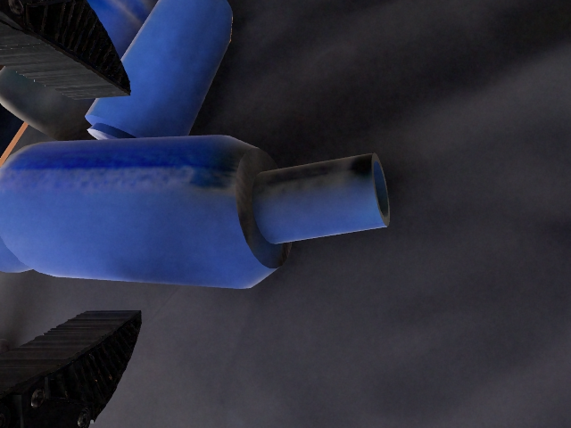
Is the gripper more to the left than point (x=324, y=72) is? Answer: Yes
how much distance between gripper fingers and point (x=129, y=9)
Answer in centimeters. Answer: 11.9 cm
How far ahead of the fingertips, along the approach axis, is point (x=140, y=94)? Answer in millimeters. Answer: 23 mm
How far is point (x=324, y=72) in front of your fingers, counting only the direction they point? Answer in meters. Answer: 0.027 m
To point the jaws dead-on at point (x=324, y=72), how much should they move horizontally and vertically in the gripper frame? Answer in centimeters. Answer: Right 9.4 cm; up 6.8 cm
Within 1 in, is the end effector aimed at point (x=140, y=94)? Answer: No
